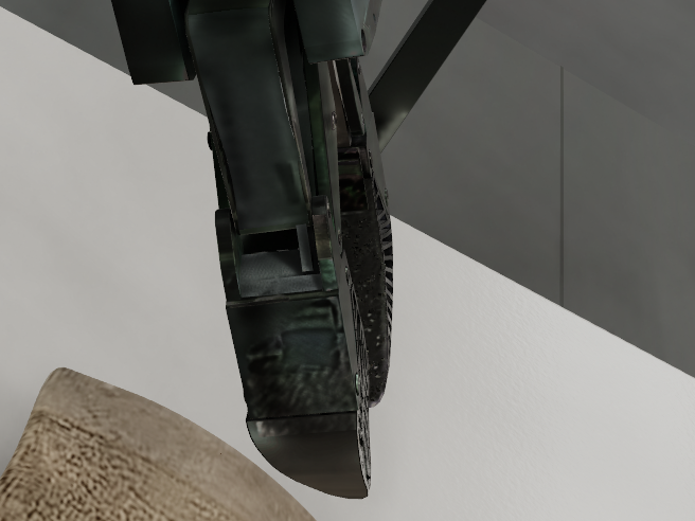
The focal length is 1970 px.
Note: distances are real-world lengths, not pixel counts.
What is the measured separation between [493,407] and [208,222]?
119 millimetres

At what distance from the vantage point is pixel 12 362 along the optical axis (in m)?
0.572

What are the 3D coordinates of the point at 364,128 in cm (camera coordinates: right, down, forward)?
(0.5, -3.5, 52.5)

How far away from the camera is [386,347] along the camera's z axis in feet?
1.780

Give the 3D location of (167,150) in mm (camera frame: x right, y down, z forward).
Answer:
(-65, -40, 716)

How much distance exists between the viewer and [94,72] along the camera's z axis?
73.5 centimetres

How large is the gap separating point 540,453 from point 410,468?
6.7cm

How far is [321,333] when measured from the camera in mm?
455

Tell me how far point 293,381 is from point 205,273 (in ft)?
0.673

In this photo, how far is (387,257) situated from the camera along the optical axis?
1.776ft

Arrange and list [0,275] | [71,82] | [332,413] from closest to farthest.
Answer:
[332,413], [0,275], [71,82]

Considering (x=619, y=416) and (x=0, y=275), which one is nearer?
(x=0, y=275)

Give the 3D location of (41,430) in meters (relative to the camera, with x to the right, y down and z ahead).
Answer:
(-0.080, 0.045, 0.520)

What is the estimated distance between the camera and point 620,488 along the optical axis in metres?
0.689

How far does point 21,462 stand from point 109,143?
8.26 inches

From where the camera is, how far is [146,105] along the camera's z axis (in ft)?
2.412

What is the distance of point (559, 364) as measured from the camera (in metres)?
0.739

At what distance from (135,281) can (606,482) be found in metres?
0.181

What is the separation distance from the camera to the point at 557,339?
2.474ft

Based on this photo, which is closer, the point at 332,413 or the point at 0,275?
the point at 332,413

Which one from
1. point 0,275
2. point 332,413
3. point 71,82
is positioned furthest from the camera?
point 71,82

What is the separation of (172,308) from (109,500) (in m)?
0.131
